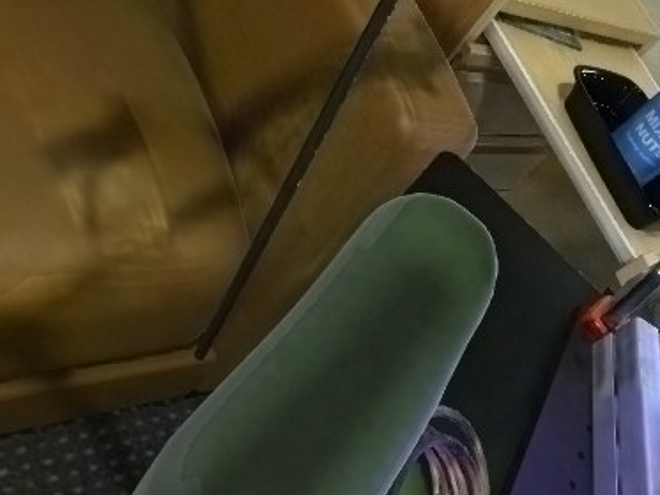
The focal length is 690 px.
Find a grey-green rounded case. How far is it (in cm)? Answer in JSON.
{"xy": [393, 340], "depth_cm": 23.2}
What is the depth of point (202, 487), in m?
0.182
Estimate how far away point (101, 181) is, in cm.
66.1
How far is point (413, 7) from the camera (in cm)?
70.1
